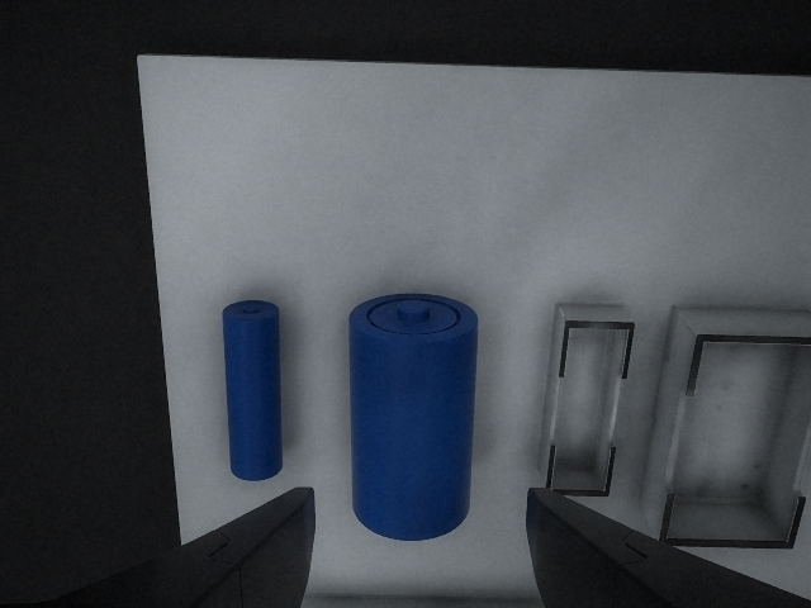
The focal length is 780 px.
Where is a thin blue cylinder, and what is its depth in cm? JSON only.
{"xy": [254, 323], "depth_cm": 20.2}
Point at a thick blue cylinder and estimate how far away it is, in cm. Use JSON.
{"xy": [427, 352], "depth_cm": 18.5}
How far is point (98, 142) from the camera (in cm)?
20.7
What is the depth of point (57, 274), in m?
0.220
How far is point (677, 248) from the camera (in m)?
0.210
